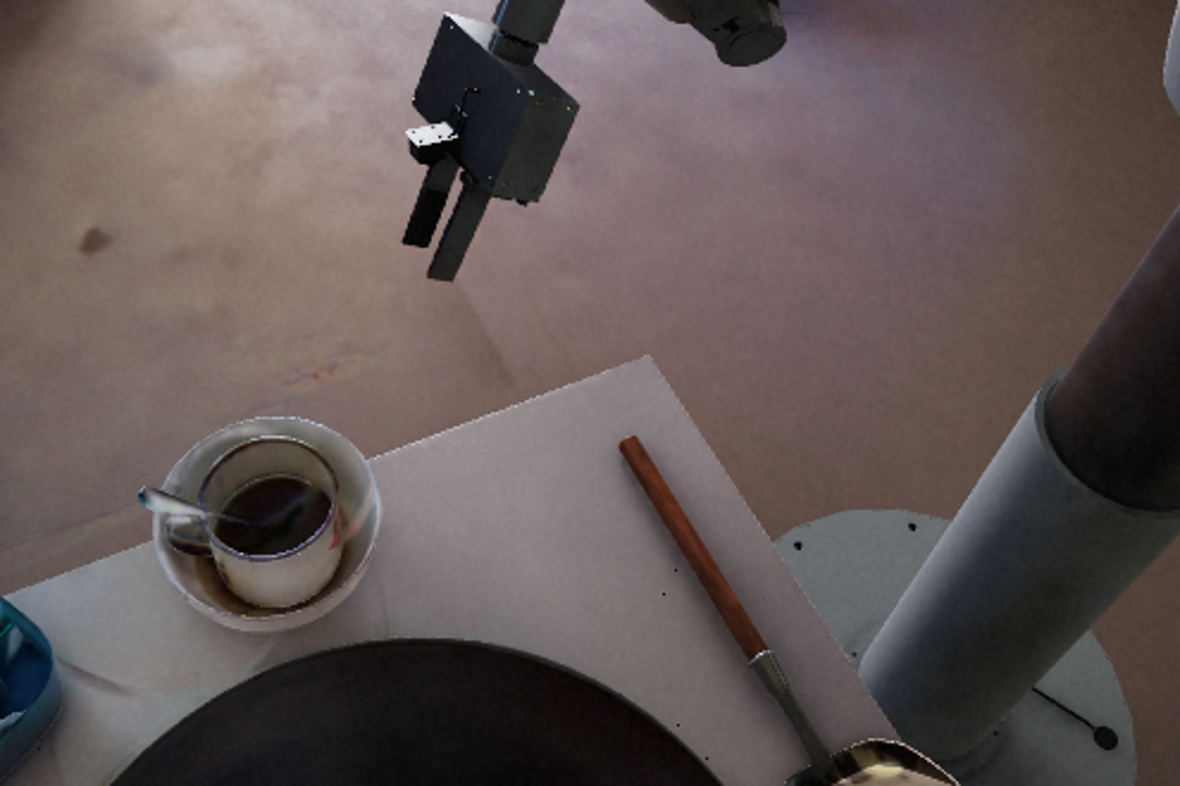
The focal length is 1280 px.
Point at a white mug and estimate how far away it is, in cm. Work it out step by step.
Position in the image: (272, 491)
Edges: (224, 582), (321, 453)
Span in pixels = √((321 - 224)² + (582 - 453)²) = 161 px
Actual span ≈ 13.1 cm
Distance = focal length · actual span / span in pixels = 1280 · 13.1 / 161 = 104.1 cm
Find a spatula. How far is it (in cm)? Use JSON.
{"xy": [890, 765], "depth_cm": 97.7}
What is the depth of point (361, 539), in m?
1.060
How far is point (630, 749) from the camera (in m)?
1.007
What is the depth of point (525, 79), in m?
0.944
